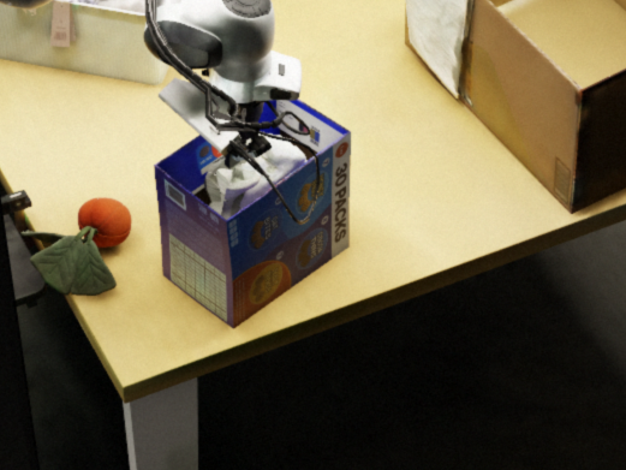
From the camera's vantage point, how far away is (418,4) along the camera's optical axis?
4.55 m

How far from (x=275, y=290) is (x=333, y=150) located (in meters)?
0.24

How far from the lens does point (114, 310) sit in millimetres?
4297

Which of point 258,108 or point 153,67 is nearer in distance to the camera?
point 258,108

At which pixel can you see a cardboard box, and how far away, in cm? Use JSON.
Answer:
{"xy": [573, 46], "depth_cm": 467.8}

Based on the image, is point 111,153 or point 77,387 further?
point 77,387

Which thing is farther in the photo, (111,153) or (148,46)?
(111,153)

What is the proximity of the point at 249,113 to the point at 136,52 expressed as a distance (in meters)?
0.56

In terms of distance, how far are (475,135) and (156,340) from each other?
65.0cm

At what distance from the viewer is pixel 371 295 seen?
4.31 meters

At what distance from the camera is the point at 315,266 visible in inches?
170.75

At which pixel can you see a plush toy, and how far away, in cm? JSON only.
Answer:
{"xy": [108, 222], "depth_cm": 433.6}

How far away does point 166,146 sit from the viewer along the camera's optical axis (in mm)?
4544

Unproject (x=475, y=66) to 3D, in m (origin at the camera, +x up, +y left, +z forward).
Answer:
(0.264, -0.254, 4.490)

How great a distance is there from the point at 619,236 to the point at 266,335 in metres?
1.33

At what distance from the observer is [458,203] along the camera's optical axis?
4437 mm

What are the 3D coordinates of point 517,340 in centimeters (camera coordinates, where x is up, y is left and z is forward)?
(-19.3, -37.2, 522.5)

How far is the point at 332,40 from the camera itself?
4.71 metres

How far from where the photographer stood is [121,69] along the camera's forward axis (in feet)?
15.19

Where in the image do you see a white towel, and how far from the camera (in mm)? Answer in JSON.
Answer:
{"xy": [433, 13], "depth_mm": 4519}
